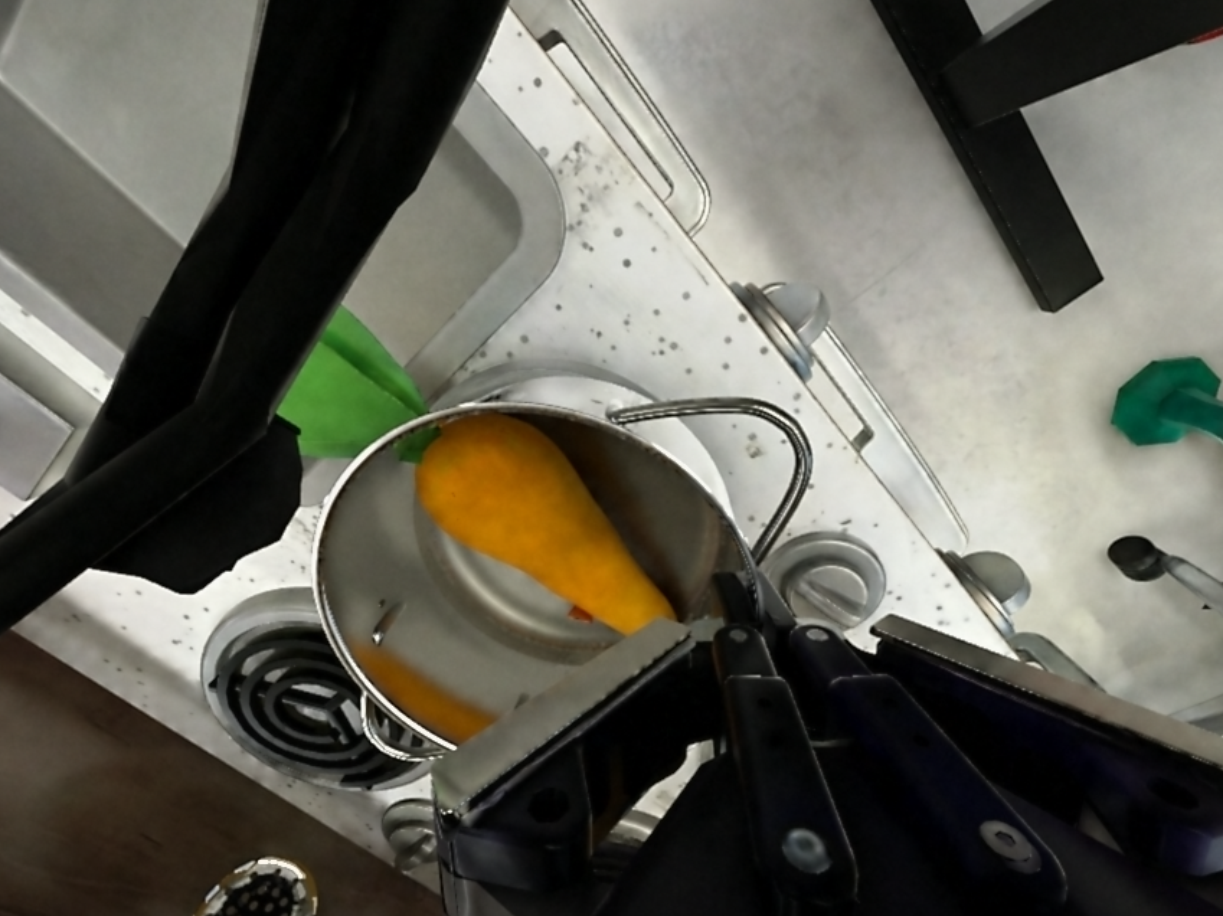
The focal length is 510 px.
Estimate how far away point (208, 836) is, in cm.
27.7
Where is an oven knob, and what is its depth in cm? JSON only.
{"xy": [807, 308], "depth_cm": 22.4}
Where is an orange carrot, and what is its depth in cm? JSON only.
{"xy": [552, 513], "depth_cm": 15.9}
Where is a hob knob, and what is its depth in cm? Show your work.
Pixel: (814, 594)
Endpoints: (789, 581), (866, 600)
Span in the image = sqrt((866 - 789)**2 + (600 - 581)**2) = 79 px
True span ~ 3.4 cm
Depth = focal length * true span / span in the image = 510 * 3.4 / 79 = 21.9 cm
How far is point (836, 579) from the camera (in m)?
0.216
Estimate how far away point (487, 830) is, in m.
0.069
